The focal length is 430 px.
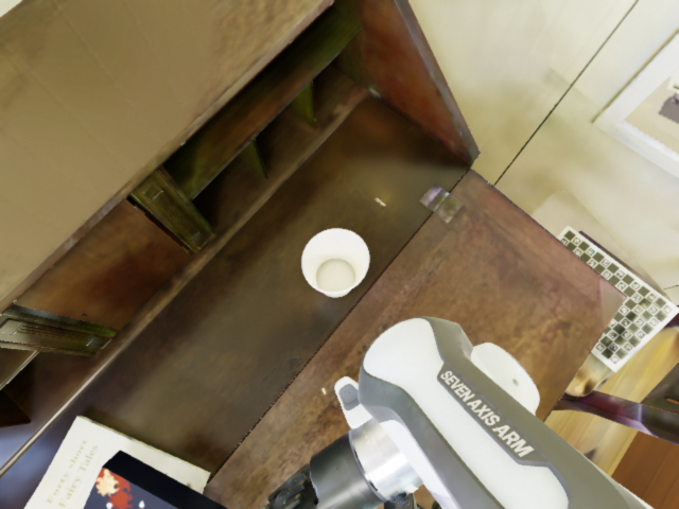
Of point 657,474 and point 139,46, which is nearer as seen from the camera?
point 139,46

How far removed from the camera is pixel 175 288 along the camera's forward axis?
66.2cm

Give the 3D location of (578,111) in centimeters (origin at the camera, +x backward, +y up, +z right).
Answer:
(-105.0, 34.4, 57.7)

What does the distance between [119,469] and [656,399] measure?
35.96 inches

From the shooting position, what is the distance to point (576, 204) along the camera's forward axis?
3.539 ft

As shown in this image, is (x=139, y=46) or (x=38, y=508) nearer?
(x=139, y=46)

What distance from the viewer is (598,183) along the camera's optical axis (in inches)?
46.67

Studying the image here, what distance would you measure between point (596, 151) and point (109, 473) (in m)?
1.210

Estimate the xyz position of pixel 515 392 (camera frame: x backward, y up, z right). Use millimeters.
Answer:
(-386, -123, 156)

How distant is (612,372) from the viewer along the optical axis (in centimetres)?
100.3

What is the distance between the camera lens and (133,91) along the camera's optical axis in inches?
18.50

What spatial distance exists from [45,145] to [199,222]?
0.215 metres

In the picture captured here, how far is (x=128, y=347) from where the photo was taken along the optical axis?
2.109 ft

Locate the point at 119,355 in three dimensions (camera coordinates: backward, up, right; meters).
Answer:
(-0.639, -0.149, -0.324)

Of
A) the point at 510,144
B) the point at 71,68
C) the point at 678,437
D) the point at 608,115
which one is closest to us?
the point at 71,68

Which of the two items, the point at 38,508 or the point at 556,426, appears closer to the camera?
the point at 38,508

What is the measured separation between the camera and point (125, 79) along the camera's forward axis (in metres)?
0.474

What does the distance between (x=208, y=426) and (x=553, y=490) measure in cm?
53.1

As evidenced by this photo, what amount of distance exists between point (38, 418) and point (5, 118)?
0.409m

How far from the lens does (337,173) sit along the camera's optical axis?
2.372ft

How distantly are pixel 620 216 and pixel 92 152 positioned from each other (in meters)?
1.304

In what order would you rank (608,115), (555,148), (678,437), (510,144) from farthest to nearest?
1. (510,144)
2. (555,148)
3. (608,115)
4. (678,437)

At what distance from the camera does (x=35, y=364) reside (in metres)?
0.630
